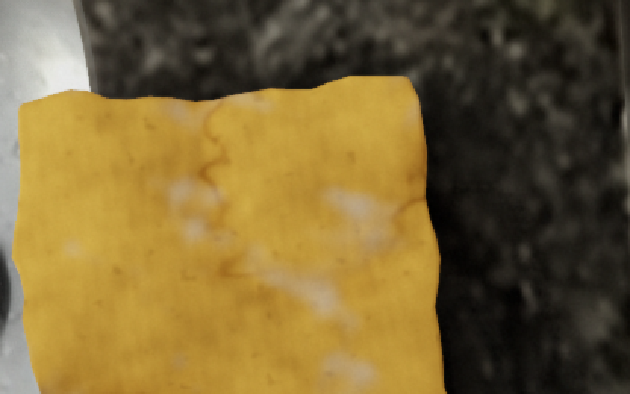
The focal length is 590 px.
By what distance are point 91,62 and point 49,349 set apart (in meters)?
0.058

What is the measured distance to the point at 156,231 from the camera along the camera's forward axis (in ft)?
0.321

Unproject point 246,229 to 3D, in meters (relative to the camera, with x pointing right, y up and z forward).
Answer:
(-0.012, -0.006, 0.100)

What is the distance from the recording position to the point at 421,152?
105 millimetres

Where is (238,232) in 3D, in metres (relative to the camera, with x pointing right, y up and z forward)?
(-0.013, -0.006, 0.101)

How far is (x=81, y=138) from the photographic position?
9.8 centimetres

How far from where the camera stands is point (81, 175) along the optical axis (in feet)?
0.320

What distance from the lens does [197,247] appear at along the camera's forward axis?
9.9 cm

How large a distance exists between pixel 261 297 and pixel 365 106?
3.7cm

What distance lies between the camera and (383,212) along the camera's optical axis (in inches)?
4.04

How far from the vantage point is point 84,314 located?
95 mm

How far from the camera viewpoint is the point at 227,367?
0.097m

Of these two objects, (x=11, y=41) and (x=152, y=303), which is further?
(x=11, y=41)

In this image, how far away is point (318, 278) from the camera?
0.332 ft

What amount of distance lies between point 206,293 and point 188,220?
0.013 metres

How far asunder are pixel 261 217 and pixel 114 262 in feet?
0.085

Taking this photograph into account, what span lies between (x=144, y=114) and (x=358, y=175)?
38 millimetres

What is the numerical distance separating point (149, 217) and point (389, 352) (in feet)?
0.152

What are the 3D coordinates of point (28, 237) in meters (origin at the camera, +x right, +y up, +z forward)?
(-0.048, -0.007, 0.096)

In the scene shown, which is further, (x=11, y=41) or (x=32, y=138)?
(x=11, y=41)
